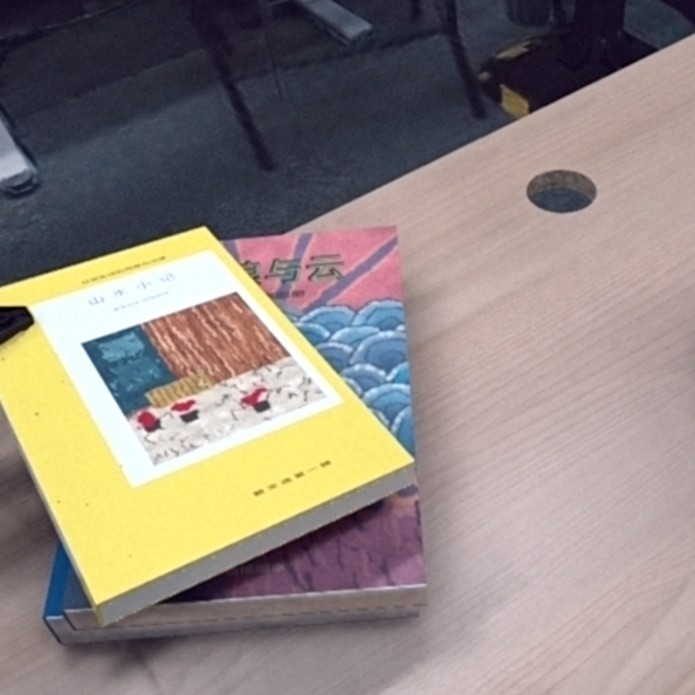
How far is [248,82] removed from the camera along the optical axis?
2.076m

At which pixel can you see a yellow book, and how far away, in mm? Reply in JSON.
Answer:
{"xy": [195, 410], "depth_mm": 449}

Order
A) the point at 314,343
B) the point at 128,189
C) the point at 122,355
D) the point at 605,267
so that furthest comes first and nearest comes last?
the point at 128,189 → the point at 605,267 → the point at 314,343 → the point at 122,355

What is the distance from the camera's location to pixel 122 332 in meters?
0.495

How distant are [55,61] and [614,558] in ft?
6.769

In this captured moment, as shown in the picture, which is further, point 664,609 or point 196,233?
point 196,233

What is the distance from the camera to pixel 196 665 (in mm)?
462

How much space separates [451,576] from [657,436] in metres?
0.140

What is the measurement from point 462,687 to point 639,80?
513mm

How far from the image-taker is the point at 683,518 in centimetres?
48.9

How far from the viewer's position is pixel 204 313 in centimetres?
50.6

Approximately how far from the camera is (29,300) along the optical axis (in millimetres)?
516

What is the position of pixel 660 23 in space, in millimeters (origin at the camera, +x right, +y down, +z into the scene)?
(673, -697, 2075)

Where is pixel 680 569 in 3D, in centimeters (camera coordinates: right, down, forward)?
(16.1, 10.7, 47.0)

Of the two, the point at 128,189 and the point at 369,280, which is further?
the point at 128,189

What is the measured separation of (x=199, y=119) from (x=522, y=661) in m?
1.709

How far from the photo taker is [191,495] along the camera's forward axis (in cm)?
40.9

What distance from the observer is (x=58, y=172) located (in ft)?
6.294
